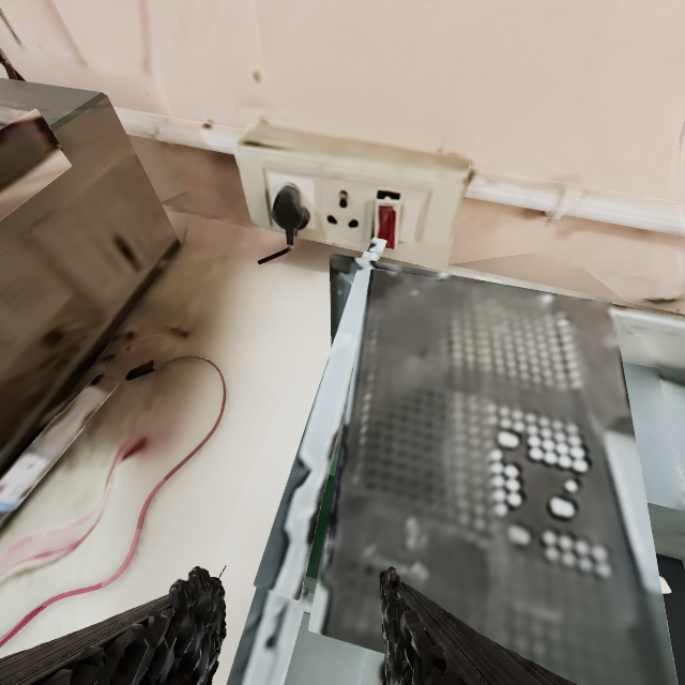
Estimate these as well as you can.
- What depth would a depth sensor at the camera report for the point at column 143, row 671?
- It's about 41 millimetres away.
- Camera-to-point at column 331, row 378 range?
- Looks like 149 millimetres.
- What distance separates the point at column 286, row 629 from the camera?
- 104 millimetres.
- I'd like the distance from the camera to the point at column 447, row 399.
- 145 millimetres from the camera.
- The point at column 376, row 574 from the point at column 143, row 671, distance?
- 92 millimetres
